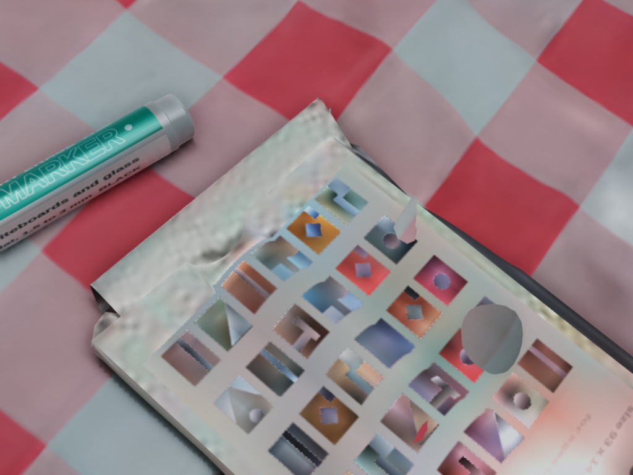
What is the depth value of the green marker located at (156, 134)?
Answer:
27 centimeters.
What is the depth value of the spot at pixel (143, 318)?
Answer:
25 centimeters.
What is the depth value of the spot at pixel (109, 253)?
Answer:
27 centimeters.
